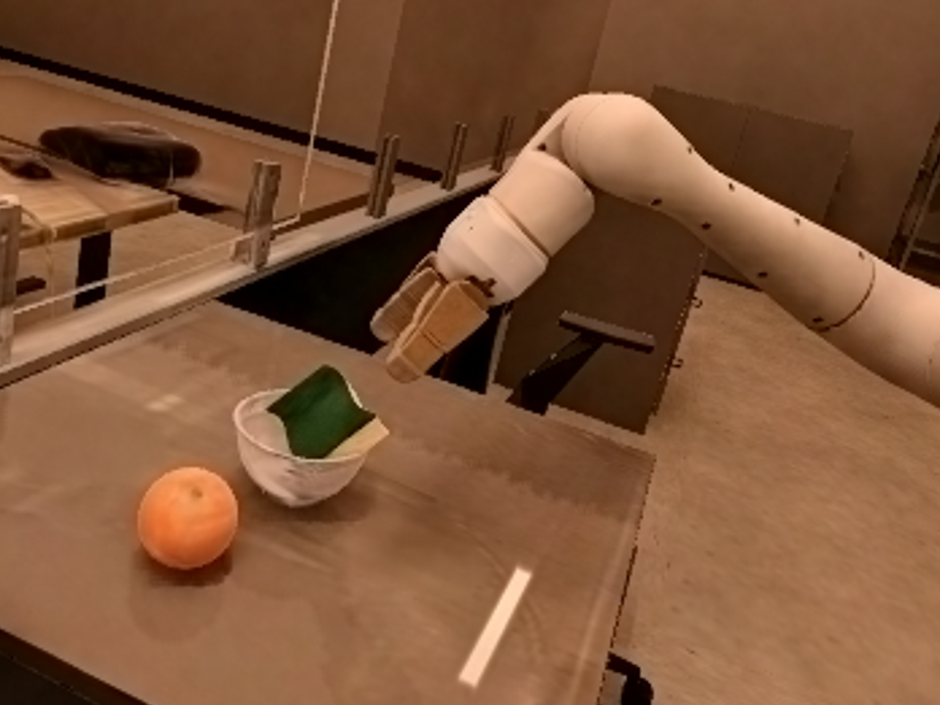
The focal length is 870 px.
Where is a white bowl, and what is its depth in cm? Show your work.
Position in the image: (298, 484)
Edges: (235, 414), (343, 487)
Size in the image = √((343 − 235)² + (487 − 414)²) = 130 px
Physical size ≈ 11.5 cm
Depth = focal length × physical size ÷ size in the image = 870 × 11.5 ÷ 130 = 77.0 cm
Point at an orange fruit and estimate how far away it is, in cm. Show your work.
Position in the image: (198, 528)
Edges: (154, 485), (221, 552)
Size in the image = √((221 − 154)² + (552 − 485)²) = 95 px
Physical size ≈ 7.2 cm
Depth = focal length × physical size ÷ size in the image = 870 × 7.2 ÷ 95 = 65.9 cm
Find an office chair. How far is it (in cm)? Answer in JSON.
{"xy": [533, 398], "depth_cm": 199.3}
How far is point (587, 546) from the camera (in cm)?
81.6
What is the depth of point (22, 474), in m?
0.739
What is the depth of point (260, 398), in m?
0.814
